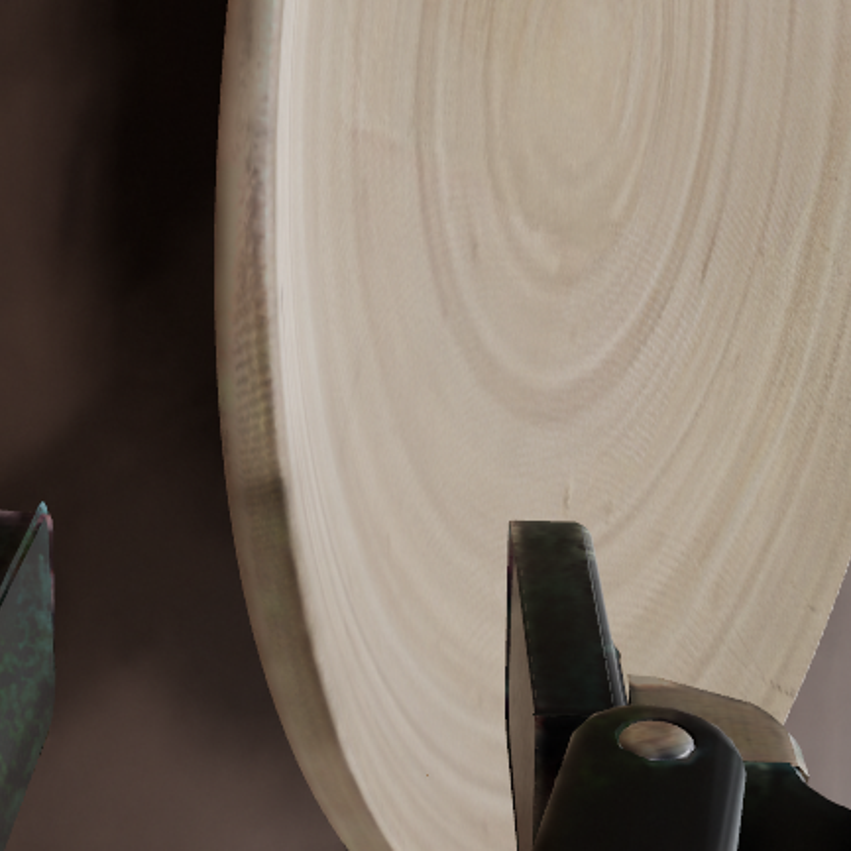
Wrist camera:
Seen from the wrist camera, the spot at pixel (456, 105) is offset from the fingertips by 2.0 cm right.
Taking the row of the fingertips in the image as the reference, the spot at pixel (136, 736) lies below it.
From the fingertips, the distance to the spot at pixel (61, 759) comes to 8.8 cm.
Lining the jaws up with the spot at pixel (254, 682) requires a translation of 1.2 cm left and 6.2 cm down.
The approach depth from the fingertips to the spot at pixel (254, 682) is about 10.0 cm.
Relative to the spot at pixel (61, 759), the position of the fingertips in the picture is higher.
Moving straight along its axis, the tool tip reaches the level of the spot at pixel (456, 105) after 12.6 cm.
